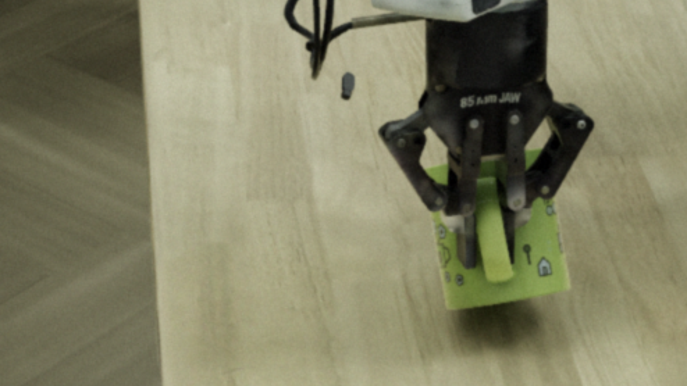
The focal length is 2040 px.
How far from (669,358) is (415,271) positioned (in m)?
0.190

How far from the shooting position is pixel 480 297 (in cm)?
132.2

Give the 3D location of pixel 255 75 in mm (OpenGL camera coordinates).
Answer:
(-72, 95, -1654)

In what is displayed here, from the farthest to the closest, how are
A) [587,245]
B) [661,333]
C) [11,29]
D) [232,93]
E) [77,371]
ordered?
[11,29], [77,371], [232,93], [587,245], [661,333]

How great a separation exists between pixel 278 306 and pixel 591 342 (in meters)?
0.212

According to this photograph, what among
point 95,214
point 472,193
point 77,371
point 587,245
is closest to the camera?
point 472,193

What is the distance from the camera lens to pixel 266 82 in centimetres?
164.5

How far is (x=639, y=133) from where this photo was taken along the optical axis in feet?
5.249

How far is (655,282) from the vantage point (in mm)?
1424

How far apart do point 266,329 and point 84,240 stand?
4.458ft

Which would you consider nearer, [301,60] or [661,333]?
[661,333]

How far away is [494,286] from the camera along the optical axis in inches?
51.88

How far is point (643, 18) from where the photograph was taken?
5.809ft

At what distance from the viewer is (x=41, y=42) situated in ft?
10.326

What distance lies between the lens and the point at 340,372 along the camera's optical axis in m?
1.321

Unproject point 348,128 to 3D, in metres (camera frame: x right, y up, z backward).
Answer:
(0.004, 0.050, -1.588)

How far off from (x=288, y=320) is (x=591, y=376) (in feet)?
0.675

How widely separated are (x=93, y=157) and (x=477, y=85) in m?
1.697

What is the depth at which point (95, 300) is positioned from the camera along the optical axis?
257.1 cm

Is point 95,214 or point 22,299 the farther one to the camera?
point 95,214

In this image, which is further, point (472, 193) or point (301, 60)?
point (301, 60)

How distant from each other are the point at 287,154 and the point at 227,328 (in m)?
0.230

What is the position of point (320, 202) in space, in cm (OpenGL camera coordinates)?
(-1.7, -0.7, -149.6)
